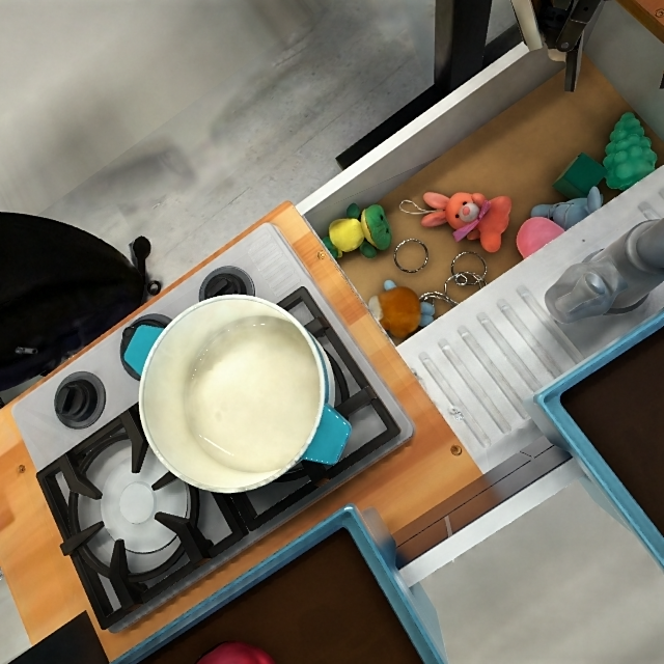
What's the z-distance of the green plush toy at (347, 229) from the camera?
[a] 17.7 inches [b] 8.2 inches [c] 3.8 inches
[a]
What's the camera depth reading for the green cube at (579, 169)?
[a] 3.0 inches [b] 9.4 inches [c] 5.3 inches [d] 16.8 inches
[d]
Estimate the real-world distance between the faucet handle at (584, 284) and the coral plush toy at (473, 209).
[a] 3.6 inches [b] 15.5 inches [c] 7.5 inches [d] 1.8 inches
[c]
In three-dimensional space, how far apart are the green cube at (579, 169) and the green grape cluster toy at (634, 154)?
[a] 1.8 inches [b] 1.2 inches [c] 0.8 inches
[a]
quick check: the stove knob at (73, 403) or the faucet handle at (584, 284) closer to cam?
[a] the stove knob [b] the faucet handle
[b]
Is the green grape cluster toy at (634, 154) more than 9 inches from where the picture was taken?
[a] No [b] Yes
[b]
Could you figure out which of the surface at (162, 56) and the surface at (53, 466) is farther away?
[a] the surface at (53, 466) [b] the surface at (162, 56)
[b]
